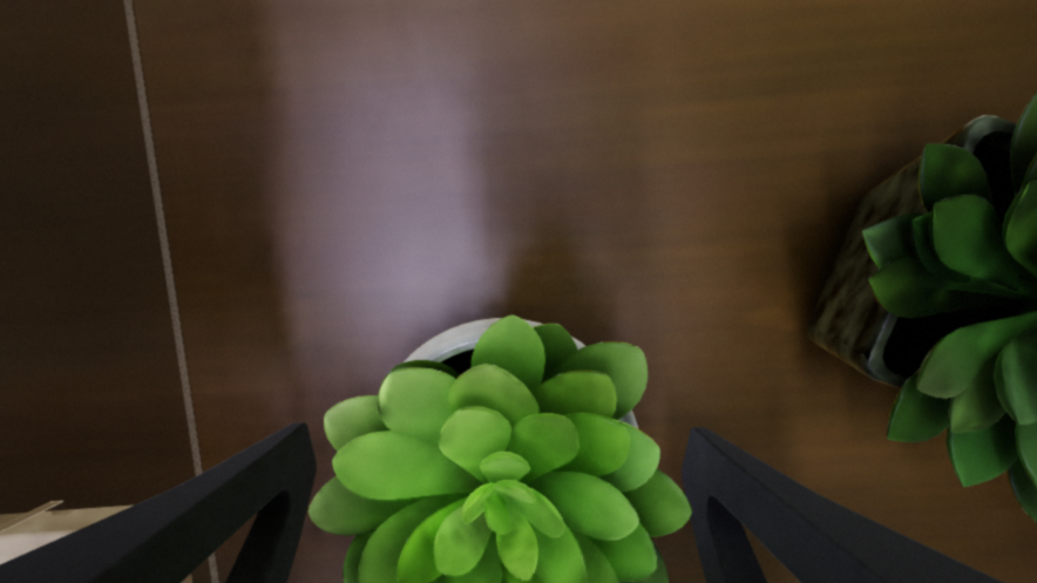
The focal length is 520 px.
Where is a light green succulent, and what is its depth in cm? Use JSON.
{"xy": [530, 503], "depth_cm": 9.0}
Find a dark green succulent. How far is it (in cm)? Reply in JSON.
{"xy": [958, 338], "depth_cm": 9.0}
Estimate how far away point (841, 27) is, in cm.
13.5
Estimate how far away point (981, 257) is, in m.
0.096
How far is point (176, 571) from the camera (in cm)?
7.2
